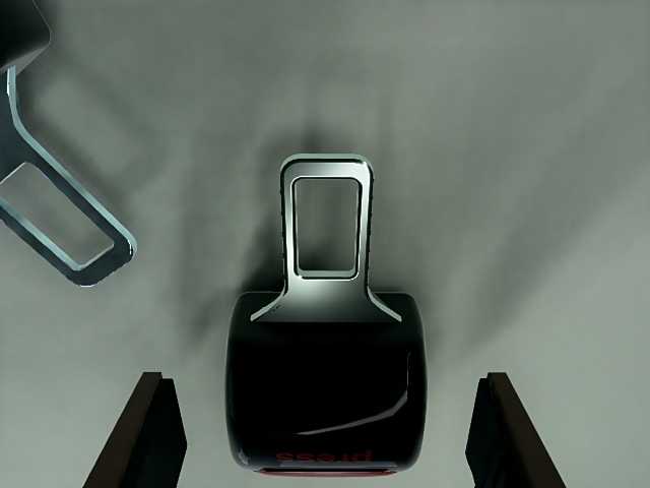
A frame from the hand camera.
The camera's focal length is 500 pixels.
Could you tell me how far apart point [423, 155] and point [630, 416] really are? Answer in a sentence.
That's roughly 11.3 cm.
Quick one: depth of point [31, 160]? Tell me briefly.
9.8 cm.
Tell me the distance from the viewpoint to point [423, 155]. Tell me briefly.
About 11.4 cm from the camera.
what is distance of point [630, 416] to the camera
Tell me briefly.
Looks like 15.7 cm.
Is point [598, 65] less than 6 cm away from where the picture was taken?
No
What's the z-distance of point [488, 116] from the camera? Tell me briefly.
Approximately 10.9 cm.
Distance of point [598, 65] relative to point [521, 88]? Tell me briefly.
Straight line: 1.6 cm.
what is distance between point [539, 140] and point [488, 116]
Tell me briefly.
Around 1.4 cm.
